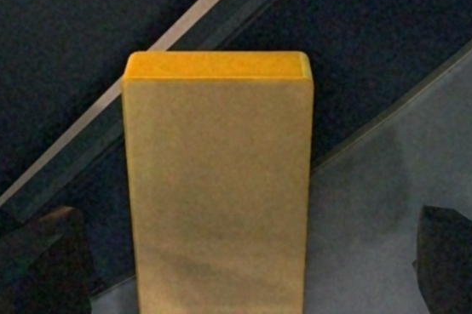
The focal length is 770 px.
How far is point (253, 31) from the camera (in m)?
0.123
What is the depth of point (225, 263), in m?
0.130
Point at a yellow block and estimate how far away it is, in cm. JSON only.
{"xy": [214, 214], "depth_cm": 12.5}
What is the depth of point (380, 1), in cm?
12.0
